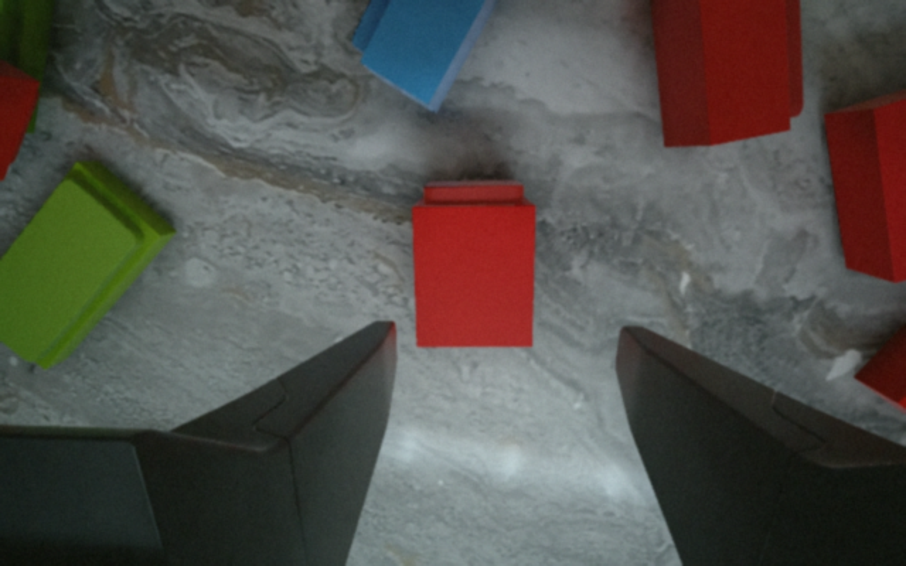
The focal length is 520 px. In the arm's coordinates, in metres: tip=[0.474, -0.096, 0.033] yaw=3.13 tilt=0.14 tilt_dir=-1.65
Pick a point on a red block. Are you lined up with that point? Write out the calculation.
Red block: at (456, 259)
Going straight down, the gripper lands at: (498, 307)
Offset right in the picture ≈ -0.011 m
Offset up in the picture ≈ 0.012 m
Picture right, in the arm's axes = (cos(yaw), sin(yaw)) = (cos(3.13), sin(3.13)) = (-1.000, 0.012)
Picture up, in the arm's axes = (-sin(yaw), cos(yaw)) = (-0.012, -1.000)
Move = offset right * picture right + offset up * picture up = -0.011 * (-1.000, 0.012) + 0.012 * (-0.012, -1.000) = (0.011, -0.012) m
Target = tip + move = (0.474, -0.096) + (0.011, -0.012) = (0.485, -0.108) m
Length of the move = sqrt(0.011^2 + (-0.012)^2) = 0.016 m
Lined up (within 0.02 m)? 0.016 < 0.02, so yes
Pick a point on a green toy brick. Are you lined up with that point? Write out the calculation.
Green toy brick: at (94, 234)
Going straight down, the gripper lands at: (498, 307)
Offset right in the picture ≈ -0.119 m
Offset up in the picture ≈ 0.015 m
Picture right, in the arm's axes = (cos(yaw), sin(yaw)) = (cos(3.13), sin(3.13)) = (-1.000, 0.012)
Picture up, in the arm's axes = (-sin(yaw), cos(yaw)) = (-0.012, -1.000)
Move = offset right * picture right + offset up * picture up = -0.119 * (-1.000, 0.012) + 0.015 * (-0.012, -1.000) = (0.119, -0.016) m
Target = tip + move = (0.474, -0.096) + (0.119, -0.016) = (0.593, -0.112) m
Length of the move = sqrt(0.119^2 + (-0.016)^2) = 0.120 m
Lined up (within 0.02 m)? 0.120 >= 0.02, so no
